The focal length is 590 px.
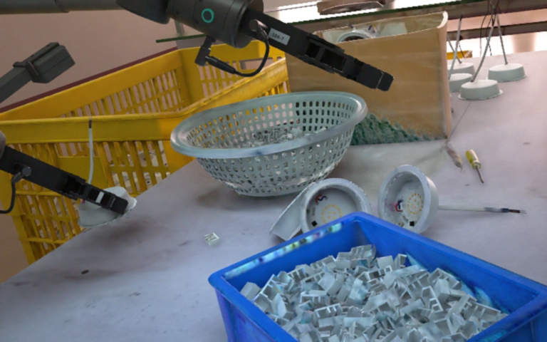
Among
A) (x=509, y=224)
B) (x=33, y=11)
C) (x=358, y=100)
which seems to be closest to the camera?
(x=509, y=224)

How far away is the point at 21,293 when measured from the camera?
2.066 feet

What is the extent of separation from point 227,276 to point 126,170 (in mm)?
782

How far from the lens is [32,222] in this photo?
138.7cm

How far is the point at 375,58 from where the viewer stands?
0.827m

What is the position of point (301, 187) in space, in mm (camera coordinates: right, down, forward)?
(35, 21, 736)

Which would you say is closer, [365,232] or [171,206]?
[365,232]

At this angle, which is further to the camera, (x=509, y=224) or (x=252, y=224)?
(x=252, y=224)

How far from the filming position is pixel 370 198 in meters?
0.693

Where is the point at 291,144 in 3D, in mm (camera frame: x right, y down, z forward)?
(20, -30, 653)

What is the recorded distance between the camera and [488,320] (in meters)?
0.378

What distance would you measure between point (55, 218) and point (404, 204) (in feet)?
3.195

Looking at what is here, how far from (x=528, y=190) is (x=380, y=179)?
7.01 inches

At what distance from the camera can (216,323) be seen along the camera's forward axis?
1.651 feet

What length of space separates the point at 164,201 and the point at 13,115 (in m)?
0.775

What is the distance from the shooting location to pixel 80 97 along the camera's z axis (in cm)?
159.2

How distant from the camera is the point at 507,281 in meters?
0.369

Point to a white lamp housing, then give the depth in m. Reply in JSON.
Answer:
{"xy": [414, 207], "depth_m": 0.589}

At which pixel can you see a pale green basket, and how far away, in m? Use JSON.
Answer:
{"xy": [359, 105], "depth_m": 0.755}
